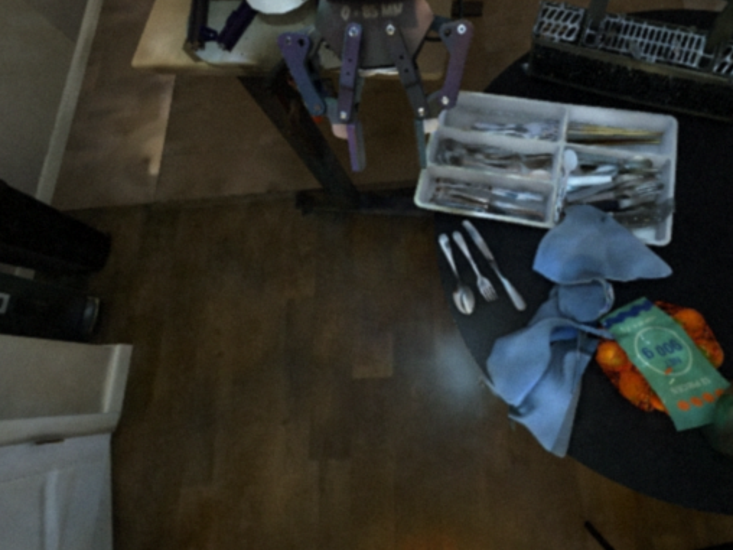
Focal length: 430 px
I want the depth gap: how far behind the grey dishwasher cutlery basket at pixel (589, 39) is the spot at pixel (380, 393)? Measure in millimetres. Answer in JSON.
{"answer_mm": 746}
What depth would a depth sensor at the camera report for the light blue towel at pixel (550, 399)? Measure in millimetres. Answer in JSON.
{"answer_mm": 726}
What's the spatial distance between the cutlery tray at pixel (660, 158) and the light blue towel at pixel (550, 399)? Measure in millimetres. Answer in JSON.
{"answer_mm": 524}
